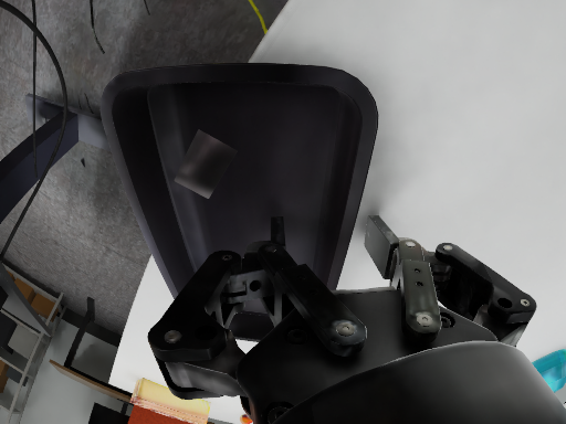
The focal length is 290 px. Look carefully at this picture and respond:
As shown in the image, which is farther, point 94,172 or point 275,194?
point 94,172

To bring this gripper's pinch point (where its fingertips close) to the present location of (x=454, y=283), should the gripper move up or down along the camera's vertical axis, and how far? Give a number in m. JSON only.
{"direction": "down", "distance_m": 0.024}

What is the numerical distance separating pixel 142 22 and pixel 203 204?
3.042 feet

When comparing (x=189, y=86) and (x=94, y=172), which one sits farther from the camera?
(x=94, y=172)

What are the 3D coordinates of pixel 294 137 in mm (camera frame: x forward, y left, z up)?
(139, -6, 36)

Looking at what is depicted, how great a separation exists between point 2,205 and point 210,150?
92.8 cm

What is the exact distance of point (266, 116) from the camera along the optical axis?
13.3 centimetres

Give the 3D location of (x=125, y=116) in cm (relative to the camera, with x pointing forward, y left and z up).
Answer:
(11.8, 7.4, 4.5)

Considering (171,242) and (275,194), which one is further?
(171,242)

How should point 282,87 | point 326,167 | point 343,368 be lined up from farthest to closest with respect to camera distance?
point 326,167
point 282,87
point 343,368

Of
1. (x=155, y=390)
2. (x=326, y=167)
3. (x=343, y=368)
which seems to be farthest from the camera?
(x=155, y=390)

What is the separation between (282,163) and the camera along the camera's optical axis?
150mm

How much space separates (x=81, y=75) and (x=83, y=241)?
1.14m

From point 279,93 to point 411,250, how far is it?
0.09 meters

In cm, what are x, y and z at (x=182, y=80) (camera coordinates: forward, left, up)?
(9.9, 3.8, 5.0)

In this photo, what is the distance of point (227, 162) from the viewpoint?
15.3cm

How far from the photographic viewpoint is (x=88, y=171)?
118.8 centimetres

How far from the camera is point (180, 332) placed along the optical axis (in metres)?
0.08

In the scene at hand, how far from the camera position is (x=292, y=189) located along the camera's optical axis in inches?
6.33

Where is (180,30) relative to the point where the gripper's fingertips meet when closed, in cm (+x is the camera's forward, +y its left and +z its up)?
(58.5, 34.6, 58.2)

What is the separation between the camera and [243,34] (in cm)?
76.7

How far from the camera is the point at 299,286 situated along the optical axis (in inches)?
3.72

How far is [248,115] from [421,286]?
0.345 feet

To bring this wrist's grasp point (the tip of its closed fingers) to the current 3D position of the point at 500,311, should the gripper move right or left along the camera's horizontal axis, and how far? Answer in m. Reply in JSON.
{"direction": "right", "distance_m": 0.053}

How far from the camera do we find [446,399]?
33 mm

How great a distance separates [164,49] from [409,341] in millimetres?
1020

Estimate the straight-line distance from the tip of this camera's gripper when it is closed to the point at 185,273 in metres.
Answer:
0.11
